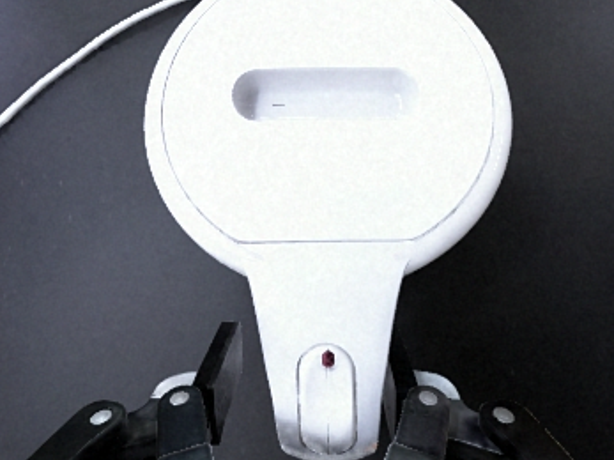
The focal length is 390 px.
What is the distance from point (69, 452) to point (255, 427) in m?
0.175

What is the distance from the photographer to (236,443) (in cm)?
25.8

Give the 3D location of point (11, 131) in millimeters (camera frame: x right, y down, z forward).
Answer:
(-228, -78, 309)

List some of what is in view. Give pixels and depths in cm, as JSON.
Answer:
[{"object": "white kettle", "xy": [273, 165], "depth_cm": 11.9}]

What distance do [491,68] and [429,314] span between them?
179 millimetres

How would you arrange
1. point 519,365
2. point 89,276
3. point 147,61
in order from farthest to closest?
point 147,61 → point 89,276 → point 519,365

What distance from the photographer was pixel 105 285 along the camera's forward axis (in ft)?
0.923

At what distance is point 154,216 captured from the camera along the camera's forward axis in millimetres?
289

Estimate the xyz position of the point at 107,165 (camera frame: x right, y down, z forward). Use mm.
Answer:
(-149, -50, 299)

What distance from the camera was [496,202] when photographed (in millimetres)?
275

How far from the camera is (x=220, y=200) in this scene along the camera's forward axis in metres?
0.120

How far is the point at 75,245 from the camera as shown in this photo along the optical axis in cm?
28.8

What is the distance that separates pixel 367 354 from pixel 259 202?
0.054 metres

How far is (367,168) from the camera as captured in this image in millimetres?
117

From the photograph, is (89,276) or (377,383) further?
(89,276)

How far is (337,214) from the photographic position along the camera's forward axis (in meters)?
0.117

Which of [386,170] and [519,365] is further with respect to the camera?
[519,365]
